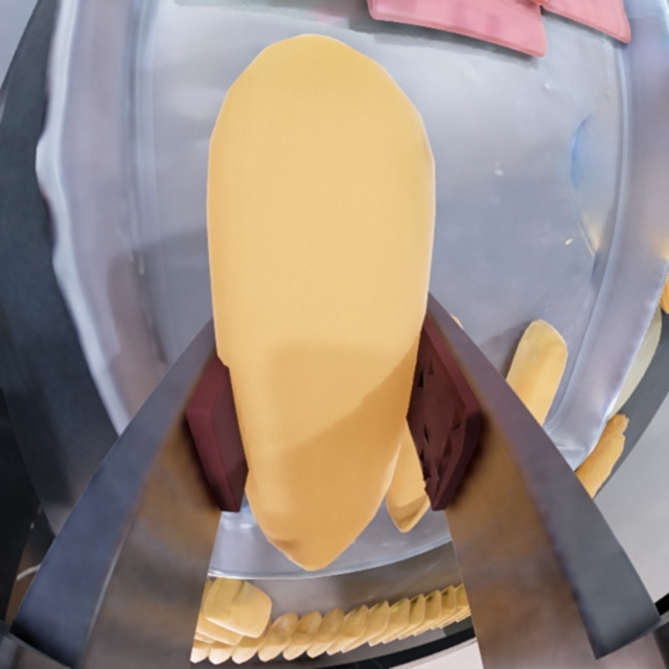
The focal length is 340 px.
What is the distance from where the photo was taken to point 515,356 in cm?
19.0

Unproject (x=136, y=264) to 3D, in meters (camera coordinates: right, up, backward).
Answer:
(-0.083, 0.029, -0.125)

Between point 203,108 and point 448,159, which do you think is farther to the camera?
point 448,159

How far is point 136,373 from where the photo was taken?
12.3cm

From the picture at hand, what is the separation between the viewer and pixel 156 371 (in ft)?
0.471

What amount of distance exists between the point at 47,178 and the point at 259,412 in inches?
3.96

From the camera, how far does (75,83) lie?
0.063m

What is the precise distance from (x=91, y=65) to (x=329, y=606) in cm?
53.5

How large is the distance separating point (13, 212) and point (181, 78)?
10.0cm

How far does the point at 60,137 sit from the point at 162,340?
0.101 m

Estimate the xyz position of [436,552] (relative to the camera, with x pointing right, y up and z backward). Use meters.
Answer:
(0.120, -0.257, -0.333)

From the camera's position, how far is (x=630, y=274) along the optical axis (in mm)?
186

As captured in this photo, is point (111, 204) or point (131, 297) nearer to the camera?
point (111, 204)

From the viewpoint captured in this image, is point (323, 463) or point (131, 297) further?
point (131, 297)

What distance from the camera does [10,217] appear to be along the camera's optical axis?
0.333 feet

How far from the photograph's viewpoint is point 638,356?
27.1cm

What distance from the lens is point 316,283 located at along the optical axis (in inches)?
1.56
